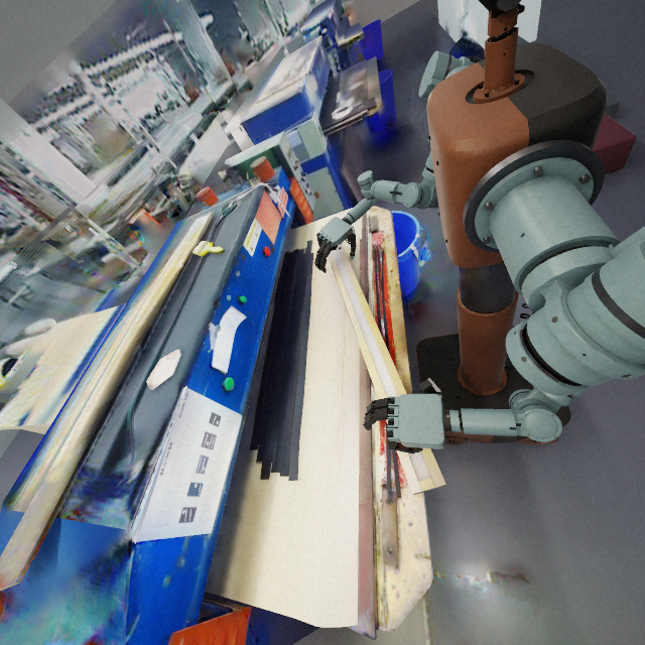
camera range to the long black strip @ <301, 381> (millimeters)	928
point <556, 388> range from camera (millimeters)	296
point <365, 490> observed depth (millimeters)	678
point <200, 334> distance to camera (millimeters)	740
